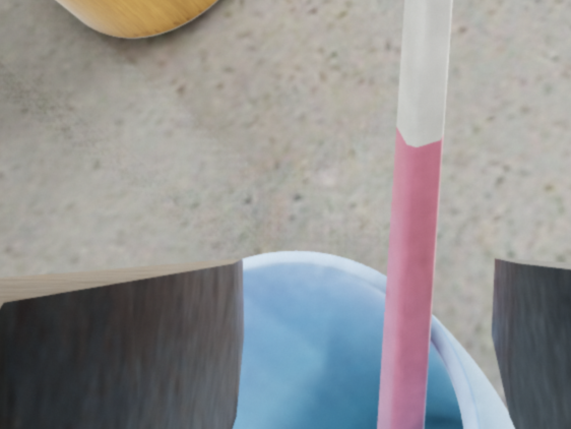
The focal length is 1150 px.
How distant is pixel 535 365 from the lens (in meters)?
0.119

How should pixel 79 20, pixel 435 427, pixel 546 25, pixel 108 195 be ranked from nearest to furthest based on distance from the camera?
pixel 435 427 → pixel 546 25 → pixel 108 195 → pixel 79 20

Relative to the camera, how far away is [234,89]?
0.369m

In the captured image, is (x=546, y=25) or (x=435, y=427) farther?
(x=546, y=25)

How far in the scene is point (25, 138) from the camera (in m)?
0.398

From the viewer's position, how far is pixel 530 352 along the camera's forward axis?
0.394ft

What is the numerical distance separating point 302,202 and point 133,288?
25.7 cm

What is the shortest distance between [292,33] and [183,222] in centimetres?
7.0

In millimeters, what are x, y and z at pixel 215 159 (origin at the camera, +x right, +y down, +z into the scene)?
(-22, -18, 363)

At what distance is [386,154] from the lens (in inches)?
13.38

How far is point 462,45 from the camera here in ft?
1.120

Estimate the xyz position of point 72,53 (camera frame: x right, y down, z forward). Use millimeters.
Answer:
(-75, -56, 402)

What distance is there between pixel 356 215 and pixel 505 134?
0.162 ft

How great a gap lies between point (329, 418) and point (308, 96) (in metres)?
0.109

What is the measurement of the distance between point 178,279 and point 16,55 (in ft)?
1.077

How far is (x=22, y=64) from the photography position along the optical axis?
16.13 inches

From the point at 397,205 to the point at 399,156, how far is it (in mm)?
11

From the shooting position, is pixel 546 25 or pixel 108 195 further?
pixel 108 195

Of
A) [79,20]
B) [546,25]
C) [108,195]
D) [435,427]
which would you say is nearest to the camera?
[435,427]

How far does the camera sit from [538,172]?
31.9 centimetres

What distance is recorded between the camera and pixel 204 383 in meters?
0.114

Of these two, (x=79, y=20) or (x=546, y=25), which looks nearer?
(x=546, y=25)

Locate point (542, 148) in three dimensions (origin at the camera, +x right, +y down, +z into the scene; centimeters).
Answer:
(7.2, -1.8, 32.1)
